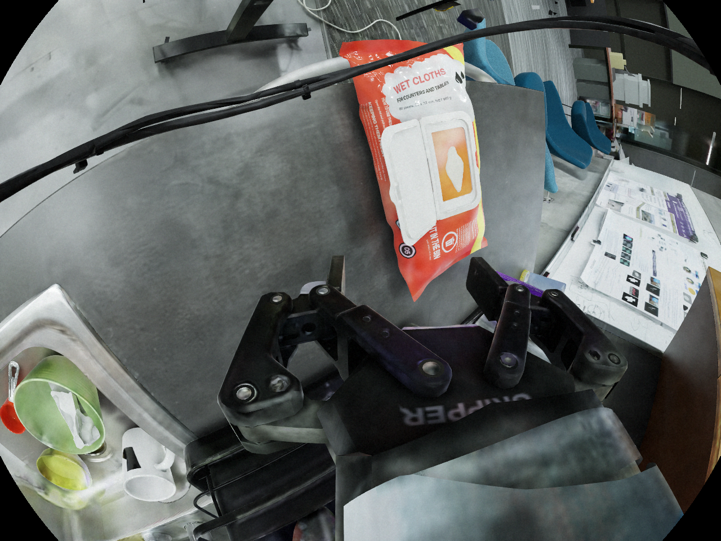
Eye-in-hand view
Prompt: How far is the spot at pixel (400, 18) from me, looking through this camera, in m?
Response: Roughly 0.531 m.

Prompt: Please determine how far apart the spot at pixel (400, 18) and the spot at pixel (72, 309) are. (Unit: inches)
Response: The distance is about 34.6 in.

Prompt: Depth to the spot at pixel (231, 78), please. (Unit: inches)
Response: That's 30.8 in.

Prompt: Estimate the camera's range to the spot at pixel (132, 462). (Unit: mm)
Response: I'd say 244 mm.

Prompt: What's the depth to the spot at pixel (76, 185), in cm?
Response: The camera is 11.9 cm from the spot at pixel (76, 185).

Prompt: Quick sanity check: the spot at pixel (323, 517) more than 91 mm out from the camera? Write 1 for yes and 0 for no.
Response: 1

